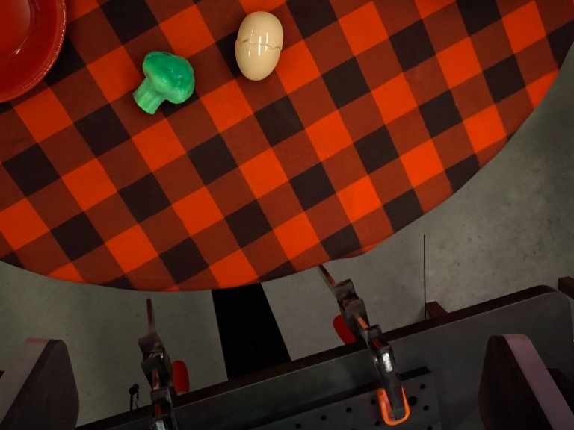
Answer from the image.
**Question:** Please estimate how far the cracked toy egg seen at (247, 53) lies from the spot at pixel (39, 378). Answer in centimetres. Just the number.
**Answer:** 49.1

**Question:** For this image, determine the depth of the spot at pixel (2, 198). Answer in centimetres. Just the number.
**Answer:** 59.7

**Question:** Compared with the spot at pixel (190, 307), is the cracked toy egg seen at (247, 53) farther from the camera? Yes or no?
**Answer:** no

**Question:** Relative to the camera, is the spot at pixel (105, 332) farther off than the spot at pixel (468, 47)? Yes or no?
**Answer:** yes

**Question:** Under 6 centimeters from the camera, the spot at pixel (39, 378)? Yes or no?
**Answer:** no

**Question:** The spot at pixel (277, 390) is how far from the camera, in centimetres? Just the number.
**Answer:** 56.9

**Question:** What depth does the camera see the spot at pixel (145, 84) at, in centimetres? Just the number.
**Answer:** 56.5

